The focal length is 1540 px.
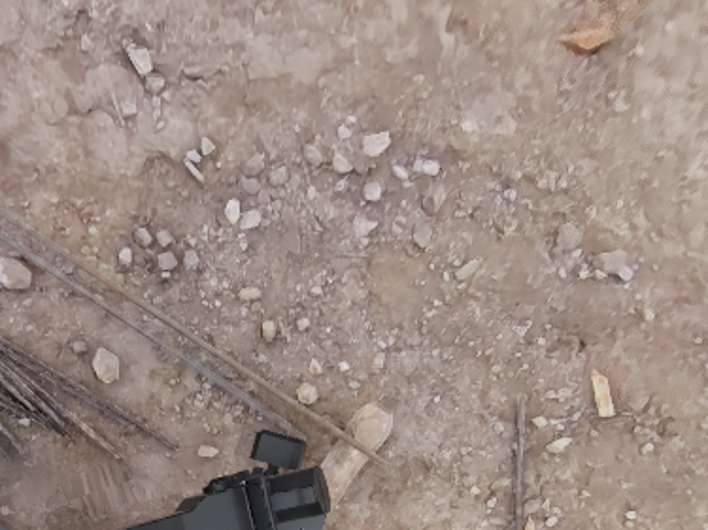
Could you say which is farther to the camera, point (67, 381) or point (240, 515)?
point (67, 381)

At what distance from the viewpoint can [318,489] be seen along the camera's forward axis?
1769 mm

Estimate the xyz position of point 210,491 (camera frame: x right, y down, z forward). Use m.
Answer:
(-0.160, 0.252, 1.722)

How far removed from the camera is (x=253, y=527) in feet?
5.872

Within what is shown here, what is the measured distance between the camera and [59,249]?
6.657 feet

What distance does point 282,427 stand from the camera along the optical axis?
2.068 meters

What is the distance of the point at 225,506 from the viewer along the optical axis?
67.22 inches

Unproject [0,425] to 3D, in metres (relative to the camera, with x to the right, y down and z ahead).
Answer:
(-0.464, 0.211, 2.041)

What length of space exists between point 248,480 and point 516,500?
1.583 feet

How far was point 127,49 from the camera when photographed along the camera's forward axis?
2110 millimetres

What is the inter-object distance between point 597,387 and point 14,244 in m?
0.806

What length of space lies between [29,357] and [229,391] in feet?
0.879

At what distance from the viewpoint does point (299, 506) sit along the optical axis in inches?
69.41

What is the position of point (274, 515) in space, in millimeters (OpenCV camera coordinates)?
(-90, 286, 1763)

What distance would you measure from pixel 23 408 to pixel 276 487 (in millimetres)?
446

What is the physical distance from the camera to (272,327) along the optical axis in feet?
6.819

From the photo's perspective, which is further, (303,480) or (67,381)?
(67,381)

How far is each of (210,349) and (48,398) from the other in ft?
0.741

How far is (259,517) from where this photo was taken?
5.750 feet

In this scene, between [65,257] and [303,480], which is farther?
[65,257]

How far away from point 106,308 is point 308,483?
444 millimetres
